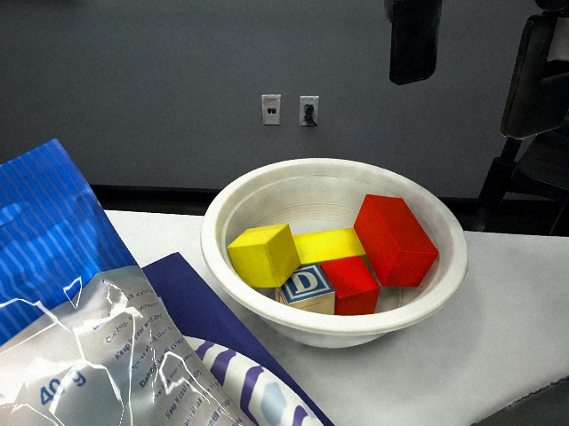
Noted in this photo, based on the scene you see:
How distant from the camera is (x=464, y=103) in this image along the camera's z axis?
4.305 ft

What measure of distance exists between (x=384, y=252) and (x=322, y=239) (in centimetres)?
4.9

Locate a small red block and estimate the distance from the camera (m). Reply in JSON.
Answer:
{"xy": [356, 290], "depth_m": 0.213}

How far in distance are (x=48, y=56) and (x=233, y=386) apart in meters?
1.578

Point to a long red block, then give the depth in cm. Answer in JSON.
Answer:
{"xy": [395, 265], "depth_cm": 20.5}

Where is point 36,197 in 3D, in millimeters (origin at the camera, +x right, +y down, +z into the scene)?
(-89, -6, 131)

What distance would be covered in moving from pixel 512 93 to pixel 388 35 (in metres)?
1.244

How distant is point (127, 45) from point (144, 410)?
4.701 feet

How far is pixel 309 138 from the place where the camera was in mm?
1438

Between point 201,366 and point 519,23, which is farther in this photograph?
point 519,23

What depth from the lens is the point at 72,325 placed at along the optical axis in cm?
10.0

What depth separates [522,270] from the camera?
271mm

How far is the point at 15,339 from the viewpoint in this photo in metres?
0.096

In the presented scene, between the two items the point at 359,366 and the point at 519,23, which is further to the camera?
the point at 519,23

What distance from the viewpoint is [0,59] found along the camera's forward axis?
4.364 ft

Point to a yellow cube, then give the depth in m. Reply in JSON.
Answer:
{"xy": [254, 254], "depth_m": 0.205}

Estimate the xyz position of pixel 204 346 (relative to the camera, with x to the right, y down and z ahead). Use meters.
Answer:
(-0.028, 0.047, 0.129)

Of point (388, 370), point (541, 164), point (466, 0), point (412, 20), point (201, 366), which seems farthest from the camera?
point (466, 0)

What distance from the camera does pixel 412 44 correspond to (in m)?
0.168

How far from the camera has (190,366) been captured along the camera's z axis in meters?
0.096
